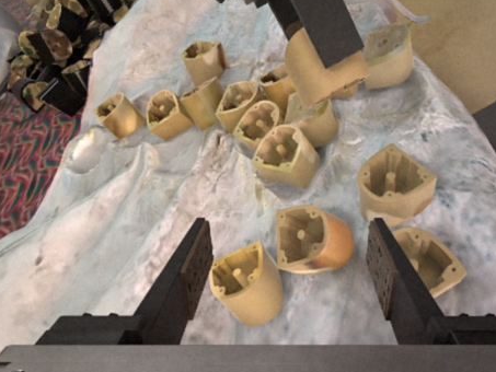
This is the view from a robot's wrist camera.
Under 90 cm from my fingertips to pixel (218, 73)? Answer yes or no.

Yes.

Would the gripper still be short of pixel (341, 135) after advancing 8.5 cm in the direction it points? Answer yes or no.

Yes.

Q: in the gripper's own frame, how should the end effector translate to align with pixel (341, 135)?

Right 5.0 cm, then up 0.8 cm.

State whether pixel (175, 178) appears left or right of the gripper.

Left.

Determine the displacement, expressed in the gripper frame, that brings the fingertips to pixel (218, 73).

Left 9.7 cm, then up 5.0 cm, then forward 35.9 cm.

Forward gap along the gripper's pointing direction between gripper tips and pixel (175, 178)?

About 22.4 cm.

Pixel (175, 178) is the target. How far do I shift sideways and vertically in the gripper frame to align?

Left 12.9 cm, then down 5.0 cm.

